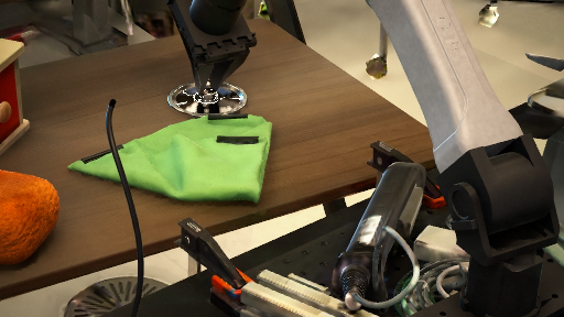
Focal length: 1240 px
does the camera sit more than 0.56 meters from the green cloth near <223, 162>
(Y/N)

Y

does the camera sit more than 0.6 meters from pixel <415, 3>
(Y/N)

Y

does the camera sit more than 2 meters from pixel <555, 313>
(Y/N)

N

does the camera sit more than 3 meters from pixel <323, 175>
(Y/N)

N

